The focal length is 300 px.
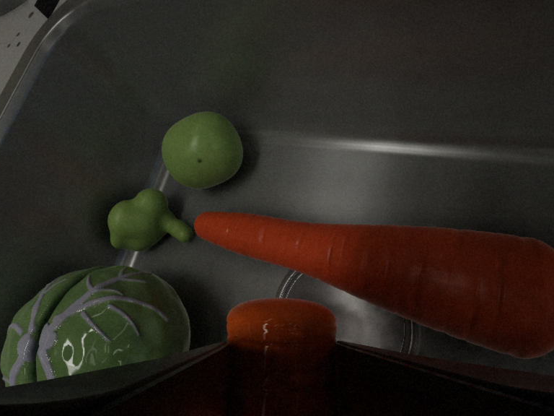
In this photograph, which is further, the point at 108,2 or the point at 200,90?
the point at 200,90

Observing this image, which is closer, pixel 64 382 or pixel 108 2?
pixel 64 382

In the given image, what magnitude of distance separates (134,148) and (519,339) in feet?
0.535

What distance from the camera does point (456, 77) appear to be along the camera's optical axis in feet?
0.294

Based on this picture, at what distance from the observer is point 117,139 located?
0.470ft

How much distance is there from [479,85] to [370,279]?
6.5cm

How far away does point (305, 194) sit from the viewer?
0.130 meters

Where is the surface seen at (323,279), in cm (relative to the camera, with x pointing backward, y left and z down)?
(-9.6, -1.5, 2.3)

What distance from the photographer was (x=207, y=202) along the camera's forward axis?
0.148 metres

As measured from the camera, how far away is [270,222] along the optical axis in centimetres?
10.7

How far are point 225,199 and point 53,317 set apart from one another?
80 mm

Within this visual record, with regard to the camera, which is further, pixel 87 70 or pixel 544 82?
pixel 87 70

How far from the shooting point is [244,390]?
7.0 cm

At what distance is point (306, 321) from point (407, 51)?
79 millimetres

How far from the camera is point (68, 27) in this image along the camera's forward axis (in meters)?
0.115

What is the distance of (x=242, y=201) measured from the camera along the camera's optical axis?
0.461 ft

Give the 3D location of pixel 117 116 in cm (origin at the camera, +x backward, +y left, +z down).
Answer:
(-14.2, 7.7, -4.4)
